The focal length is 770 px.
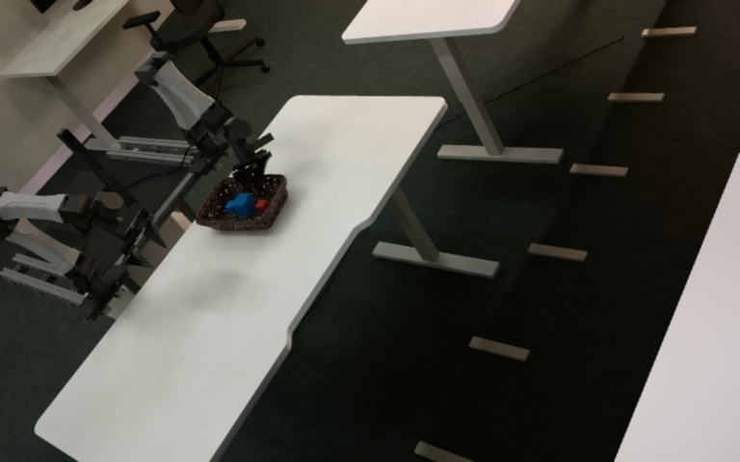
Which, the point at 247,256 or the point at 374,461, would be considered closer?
the point at 247,256

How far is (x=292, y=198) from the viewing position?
2.354m

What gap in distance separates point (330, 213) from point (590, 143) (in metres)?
1.293

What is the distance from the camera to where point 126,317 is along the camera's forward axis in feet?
7.699

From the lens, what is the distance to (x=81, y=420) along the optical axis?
2.121 meters

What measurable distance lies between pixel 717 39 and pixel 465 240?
4.255 feet

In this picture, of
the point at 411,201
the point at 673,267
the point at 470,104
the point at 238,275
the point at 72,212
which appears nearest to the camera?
the point at 72,212

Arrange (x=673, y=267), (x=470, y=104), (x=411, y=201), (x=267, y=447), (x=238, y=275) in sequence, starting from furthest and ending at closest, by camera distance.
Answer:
1. (x=411, y=201)
2. (x=470, y=104)
3. (x=267, y=447)
4. (x=673, y=267)
5. (x=238, y=275)

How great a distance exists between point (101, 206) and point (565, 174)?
174.1 cm

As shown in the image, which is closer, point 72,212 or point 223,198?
point 72,212

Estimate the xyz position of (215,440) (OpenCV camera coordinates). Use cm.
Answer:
(-37.1, 50.3, 183.8)

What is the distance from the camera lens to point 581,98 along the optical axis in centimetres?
320.9

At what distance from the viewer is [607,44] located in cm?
335.4

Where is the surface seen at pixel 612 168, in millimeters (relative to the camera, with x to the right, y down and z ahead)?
(902, -231, 2851)

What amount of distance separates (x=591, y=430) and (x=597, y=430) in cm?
1.9

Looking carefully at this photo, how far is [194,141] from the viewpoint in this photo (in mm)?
2550

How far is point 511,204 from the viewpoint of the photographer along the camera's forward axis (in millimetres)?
2990

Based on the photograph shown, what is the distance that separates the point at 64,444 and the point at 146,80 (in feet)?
3.536

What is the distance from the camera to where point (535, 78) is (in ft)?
11.302

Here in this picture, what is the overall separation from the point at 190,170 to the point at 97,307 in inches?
22.06

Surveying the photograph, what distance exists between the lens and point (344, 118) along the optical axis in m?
2.517

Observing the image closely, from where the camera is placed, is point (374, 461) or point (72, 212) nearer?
point (72, 212)

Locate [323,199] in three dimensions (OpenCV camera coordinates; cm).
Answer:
(-13.9, -9.3, 227.7)
